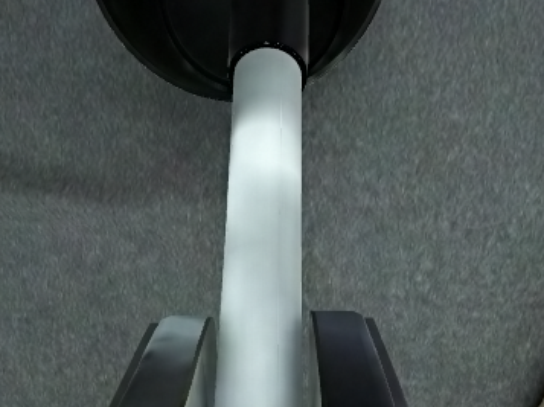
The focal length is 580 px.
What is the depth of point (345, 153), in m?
0.27
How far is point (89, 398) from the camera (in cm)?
30.3
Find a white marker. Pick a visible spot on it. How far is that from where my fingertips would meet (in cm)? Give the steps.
Where the fingertips would meet: at (260, 389), depth ≈ 7.6 cm
White marker: at (270, 230), depth ≈ 7.7 cm
Forward = object depth - fingertip depth = 7.7 - 7.6 = 0.1 cm
Right of the fingertips ≈ 0.1 cm
Down from the fingertips ≈ -2.1 cm
Total distance = sqrt(forward^2 + right^2 + down^2) = sqrt(0.1^2 + 0.1^2 + (-2.1)^2) = 2.1 cm
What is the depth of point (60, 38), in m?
0.26
